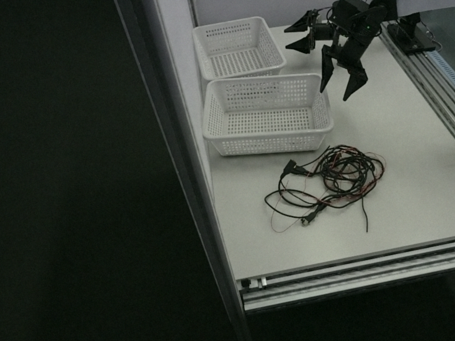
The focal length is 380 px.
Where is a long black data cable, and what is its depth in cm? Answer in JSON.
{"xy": [305, 222], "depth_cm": 92.9}
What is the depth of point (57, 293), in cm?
167.6
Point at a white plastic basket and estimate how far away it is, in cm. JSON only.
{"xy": [313, 135], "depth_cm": 102.3}
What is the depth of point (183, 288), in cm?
166.4
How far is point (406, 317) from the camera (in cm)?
153.5
